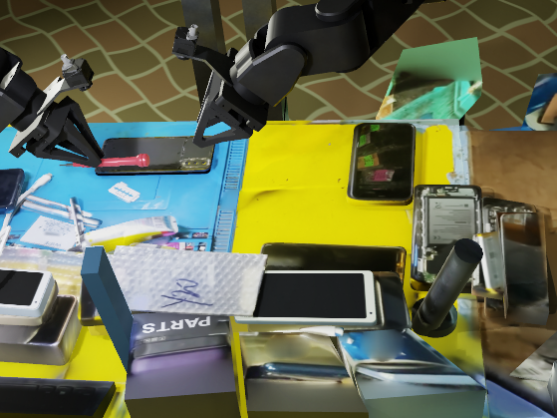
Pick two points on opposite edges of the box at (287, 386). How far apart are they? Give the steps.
Physical size ~ 11.2 cm
Edges: (244, 386), (355, 386)
Size in pixels = 355 - 244 = 111 px
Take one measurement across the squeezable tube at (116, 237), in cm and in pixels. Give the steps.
Physical size ~ 12.7 cm
Edges: (80, 247), (176, 221)
Size in pixels = sqrt((176 - 80)**2 + (247 - 221)**2) = 99 px
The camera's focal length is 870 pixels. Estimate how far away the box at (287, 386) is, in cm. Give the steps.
Distance from the camera = focal length * physical size / size in pixels = 870 * 11.2 / 111 = 87.8 cm
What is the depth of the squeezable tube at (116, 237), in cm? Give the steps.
Distance from the camera = focal length * physical size / size in pixels = 870 * 12.7 / 99 = 111.6 cm
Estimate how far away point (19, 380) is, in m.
0.94
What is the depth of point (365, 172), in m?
1.16
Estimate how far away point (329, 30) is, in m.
0.94
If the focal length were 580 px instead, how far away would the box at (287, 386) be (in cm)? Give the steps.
Distance from the camera = focal length * physical size / size in pixels = 580 * 11.2 / 111 = 58.5 cm
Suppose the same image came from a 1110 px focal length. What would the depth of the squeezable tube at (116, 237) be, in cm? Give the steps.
Distance from the camera = focal length * physical size / size in pixels = 1110 * 12.7 / 99 = 142.4 cm
